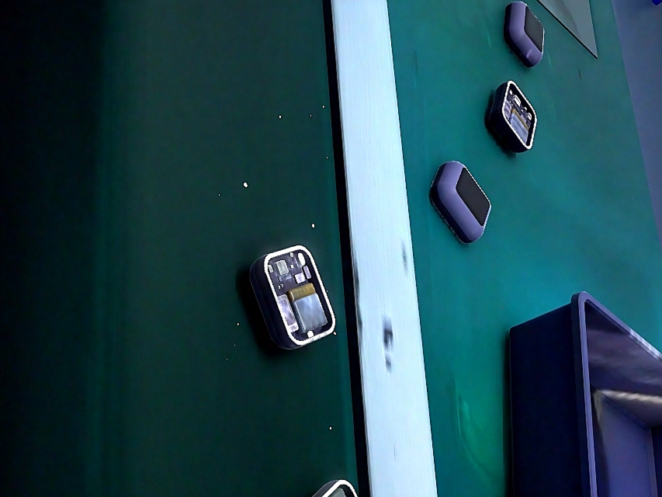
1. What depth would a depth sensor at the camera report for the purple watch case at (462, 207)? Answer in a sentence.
Seen from the camera, the purple watch case at (462, 207) lies at a depth of 0.663 meters.
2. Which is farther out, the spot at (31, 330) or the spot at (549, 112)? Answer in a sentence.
As for the spot at (31, 330) and the spot at (549, 112), the farther away is the spot at (549, 112).
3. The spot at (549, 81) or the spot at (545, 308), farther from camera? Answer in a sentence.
For the spot at (549, 81) versus the spot at (545, 308), the deeper object is the spot at (549, 81).
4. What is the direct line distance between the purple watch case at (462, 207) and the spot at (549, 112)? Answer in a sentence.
Going straight from the purple watch case at (462, 207) to the spot at (549, 112) covers 0.215 meters.
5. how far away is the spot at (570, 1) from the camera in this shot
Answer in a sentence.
In this image, the depth of the spot at (570, 1) is roughly 0.949 meters.
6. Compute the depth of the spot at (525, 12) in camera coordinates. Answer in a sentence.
Measured from the camera, the spot at (525, 12) is 0.829 meters away.
